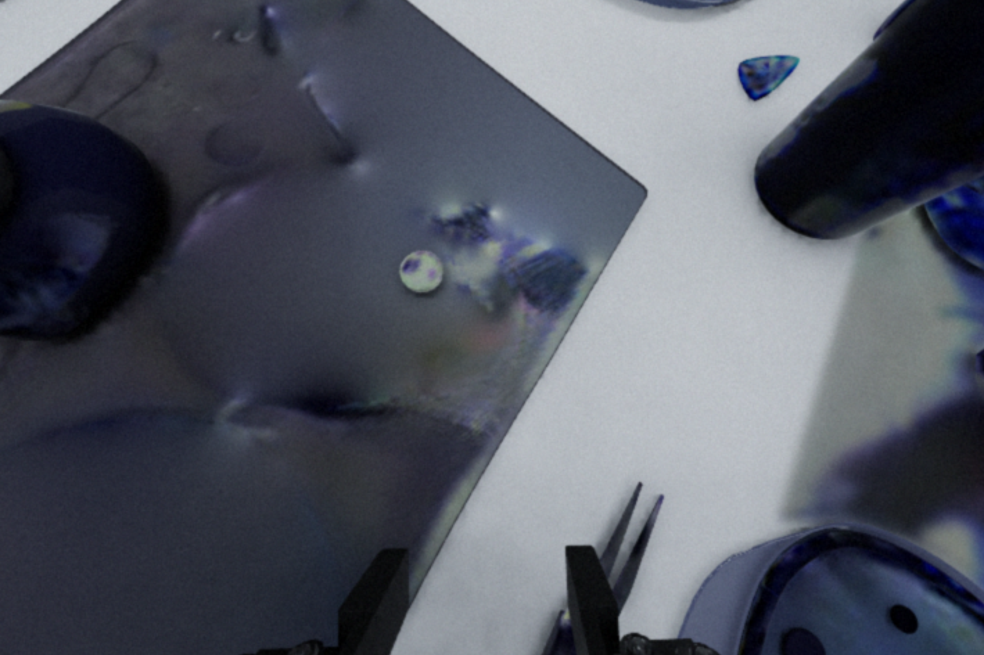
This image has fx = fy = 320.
Centering the claw on the small disc at (427, 270) means moving it 4cm left and 9cm up.
You point straight at point (779, 208) after moving 14cm right and 13cm up.
Relative to the gripper's fingertips, point (792, 601) is positioned 12cm right, 4cm down and 5cm forward.
